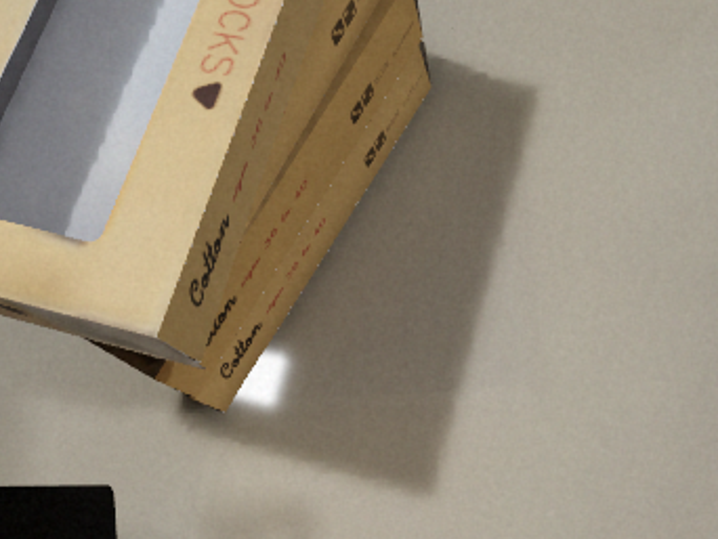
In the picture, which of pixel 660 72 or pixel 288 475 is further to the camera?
pixel 660 72

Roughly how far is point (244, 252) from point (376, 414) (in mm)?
89

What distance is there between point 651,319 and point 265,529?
180 mm

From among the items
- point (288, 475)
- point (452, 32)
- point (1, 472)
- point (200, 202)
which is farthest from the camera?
point (452, 32)

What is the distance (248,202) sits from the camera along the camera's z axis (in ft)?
0.73

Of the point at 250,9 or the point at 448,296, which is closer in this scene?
the point at 250,9

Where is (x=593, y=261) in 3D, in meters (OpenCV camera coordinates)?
(0.101, -0.004, 0.309)

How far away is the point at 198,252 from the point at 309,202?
0.11 metres

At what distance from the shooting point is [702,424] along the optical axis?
0.914 ft

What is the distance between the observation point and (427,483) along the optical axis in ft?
0.95

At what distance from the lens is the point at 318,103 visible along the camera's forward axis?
0.901ft

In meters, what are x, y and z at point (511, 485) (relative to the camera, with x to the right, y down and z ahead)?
(0.060, 0.086, 0.285)

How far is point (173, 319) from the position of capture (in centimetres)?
18.7

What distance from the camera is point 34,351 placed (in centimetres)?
34.3

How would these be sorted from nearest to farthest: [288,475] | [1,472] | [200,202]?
1. [200,202]
2. [288,475]
3. [1,472]

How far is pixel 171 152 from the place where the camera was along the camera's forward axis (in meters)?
0.20

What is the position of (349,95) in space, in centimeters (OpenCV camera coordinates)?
(-0.3, -6.6, 28.6)

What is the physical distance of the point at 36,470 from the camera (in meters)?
0.32

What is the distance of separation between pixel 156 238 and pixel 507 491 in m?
0.17

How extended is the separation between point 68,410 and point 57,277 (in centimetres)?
16.1

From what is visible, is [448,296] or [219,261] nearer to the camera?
[219,261]

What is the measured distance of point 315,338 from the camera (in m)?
0.32

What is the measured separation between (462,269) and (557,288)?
0.04 meters
